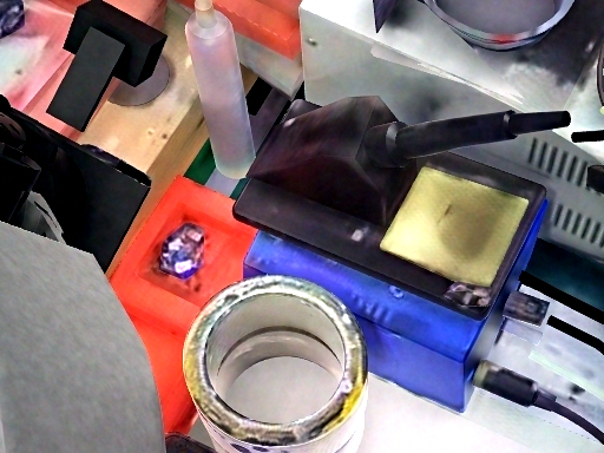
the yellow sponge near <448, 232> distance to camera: 27.4 in.
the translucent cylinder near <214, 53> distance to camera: 27.4 in.
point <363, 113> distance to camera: 26.5 in.
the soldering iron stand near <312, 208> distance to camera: 28.0 in.
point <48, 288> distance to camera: 18.0 in.
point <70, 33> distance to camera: 24.7 in.
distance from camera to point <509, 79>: 26.6 in.
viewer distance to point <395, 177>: 26.9 in.
